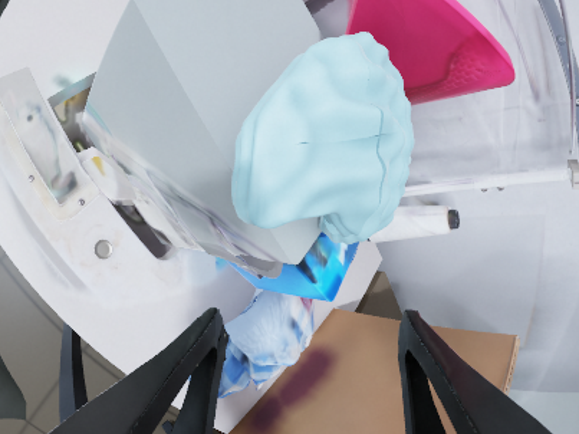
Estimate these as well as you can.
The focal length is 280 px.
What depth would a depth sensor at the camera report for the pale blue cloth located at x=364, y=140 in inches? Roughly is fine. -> 6
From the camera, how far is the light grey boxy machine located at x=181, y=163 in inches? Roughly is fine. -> 8
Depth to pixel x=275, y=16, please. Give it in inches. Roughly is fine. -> 8
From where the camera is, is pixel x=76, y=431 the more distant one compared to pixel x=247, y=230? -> nope
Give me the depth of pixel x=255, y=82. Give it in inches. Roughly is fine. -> 7
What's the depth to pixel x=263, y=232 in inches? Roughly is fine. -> 8
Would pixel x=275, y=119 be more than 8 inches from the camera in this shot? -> nope
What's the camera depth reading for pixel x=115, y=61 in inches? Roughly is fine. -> 7
